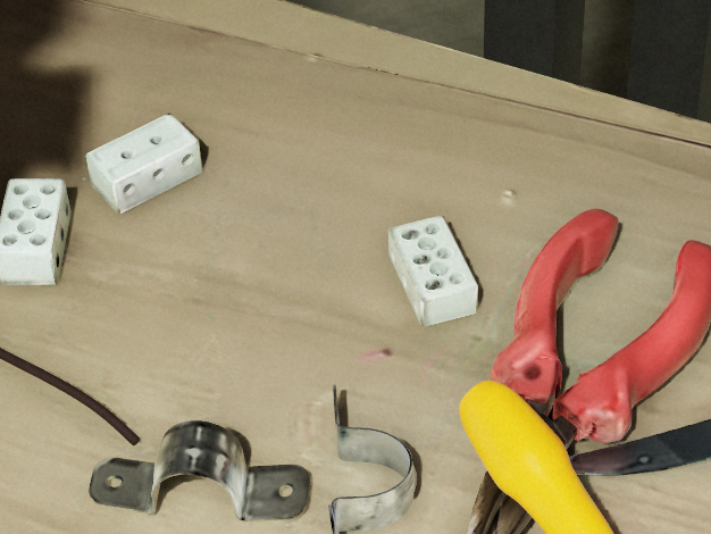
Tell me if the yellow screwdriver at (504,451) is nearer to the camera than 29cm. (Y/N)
N.
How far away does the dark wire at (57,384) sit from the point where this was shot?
62.9cm.
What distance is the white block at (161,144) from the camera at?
69.6cm.
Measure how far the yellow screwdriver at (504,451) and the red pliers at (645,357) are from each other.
7.2cm.
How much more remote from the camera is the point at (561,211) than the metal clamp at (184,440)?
9.9cm.
